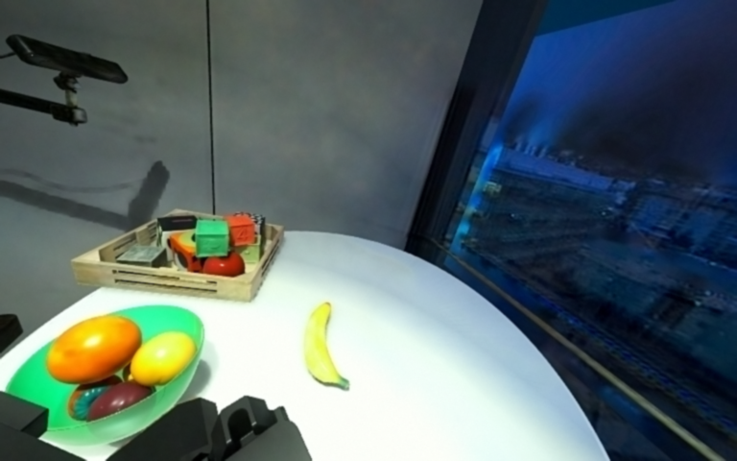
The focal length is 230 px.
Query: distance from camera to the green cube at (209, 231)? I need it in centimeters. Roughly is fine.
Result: That's 46 cm.
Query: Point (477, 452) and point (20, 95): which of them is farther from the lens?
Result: Point (20, 95), I'd say.
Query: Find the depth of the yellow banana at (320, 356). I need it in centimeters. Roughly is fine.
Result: 36 cm from the camera.
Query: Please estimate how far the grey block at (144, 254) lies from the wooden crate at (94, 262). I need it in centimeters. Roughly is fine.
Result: 6 cm or so.
